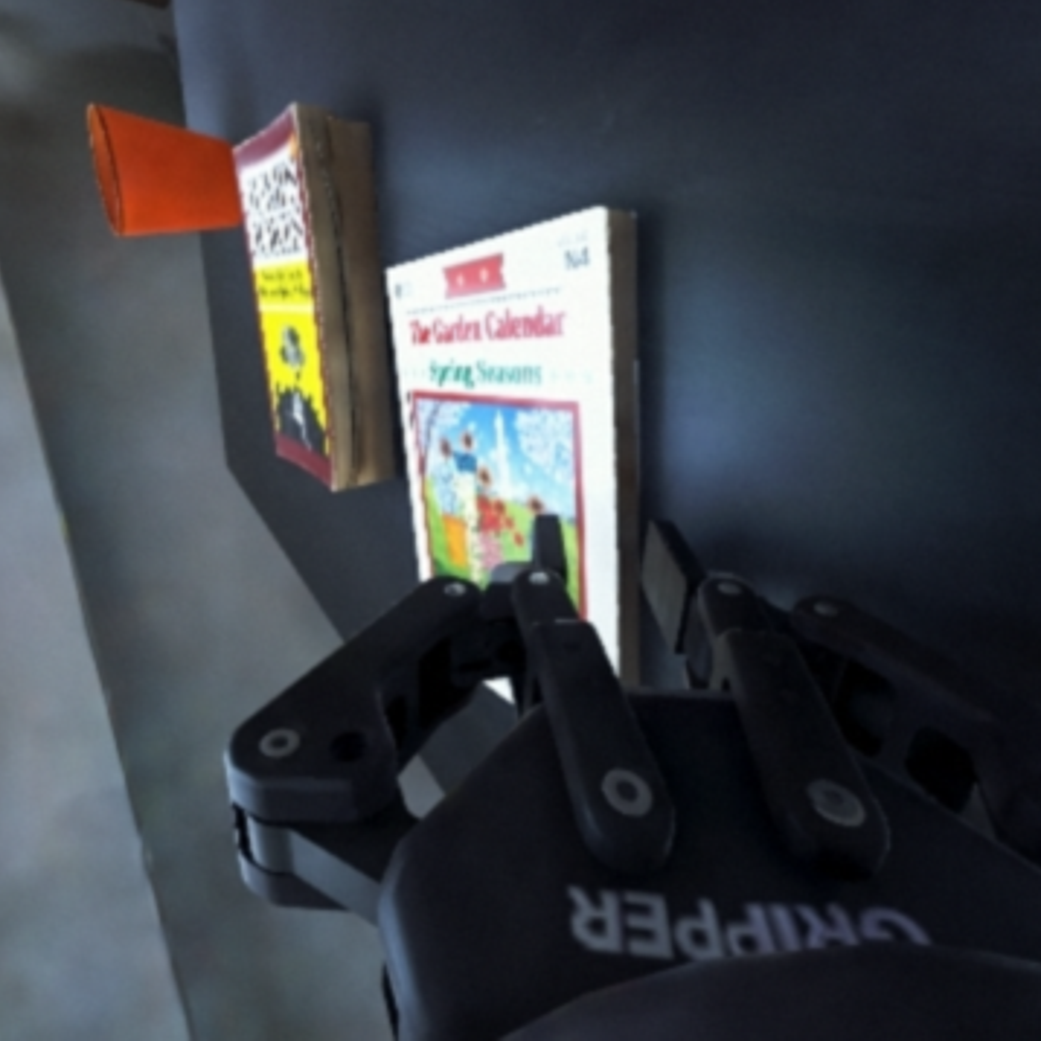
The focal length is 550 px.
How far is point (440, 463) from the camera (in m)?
0.251
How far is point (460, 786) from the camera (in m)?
0.076
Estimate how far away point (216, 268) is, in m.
0.511
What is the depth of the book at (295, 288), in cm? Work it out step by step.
Actual span ≈ 18.3 cm
Edges: (283, 113), (308, 471)
Apparent span = √((308 − 283)² + (471 − 113)²) = 359 px
Distance from the camera = focal length × actual span / apparent span = 550 × 18.3 / 359 = 28.0 cm
